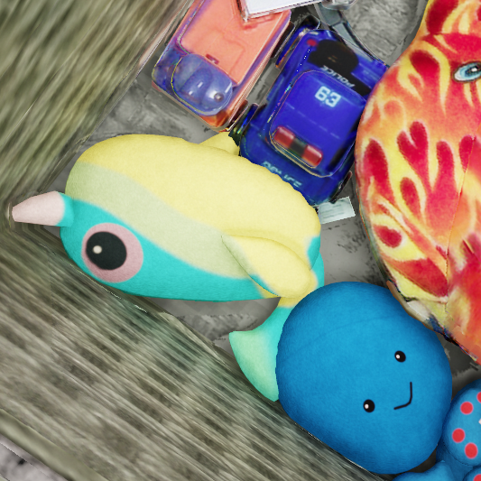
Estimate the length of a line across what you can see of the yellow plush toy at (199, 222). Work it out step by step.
Real size ≈ 13.6 cm
Edge pixels: (90, 147), (305, 295)
Size in the image = √((305 - 90)² + (295 - 147)²) = 261 px
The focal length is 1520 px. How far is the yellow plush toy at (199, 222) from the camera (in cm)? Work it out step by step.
Distance = focal length × real size / size in the image = 1520 × 13.6 / 261 = 79.2 cm
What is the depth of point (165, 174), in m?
0.76
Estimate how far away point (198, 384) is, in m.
0.72
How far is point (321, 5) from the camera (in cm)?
82.4
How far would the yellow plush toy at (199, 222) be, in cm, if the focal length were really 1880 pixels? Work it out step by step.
Distance = focal length × real size / size in the image = 1880 × 13.6 / 261 = 98.0 cm
